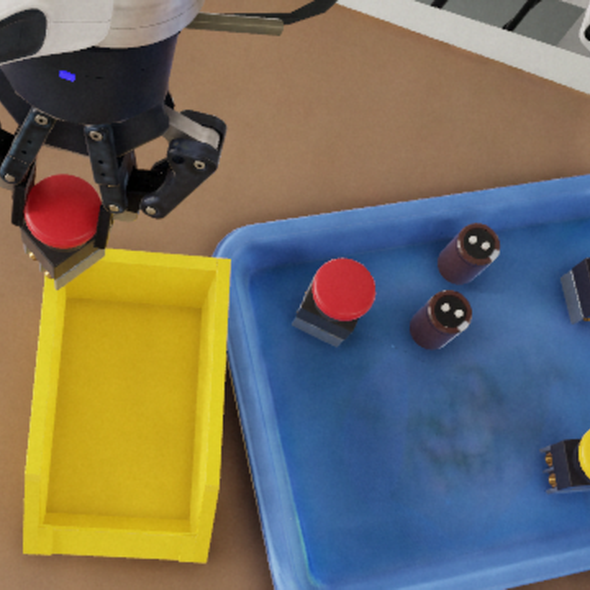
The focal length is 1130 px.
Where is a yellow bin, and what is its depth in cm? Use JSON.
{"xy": [145, 325], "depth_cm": 74.8}
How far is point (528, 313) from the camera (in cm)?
79.1
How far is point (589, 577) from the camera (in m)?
0.75
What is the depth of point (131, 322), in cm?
74.8
